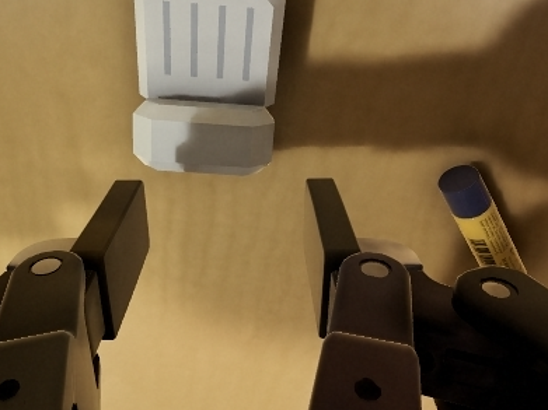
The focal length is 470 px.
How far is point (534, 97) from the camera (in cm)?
17.1
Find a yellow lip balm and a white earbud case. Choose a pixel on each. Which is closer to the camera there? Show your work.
Yellow lip balm: at (494, 238), depth ≈ 18.6 cm
White earbud case: at (216, 111), depth ≈ 14.0 cm
Compare the depths: 14.0 < 18.6
Closer: white earbud case
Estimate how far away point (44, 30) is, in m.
0.159
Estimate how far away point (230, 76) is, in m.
0.144
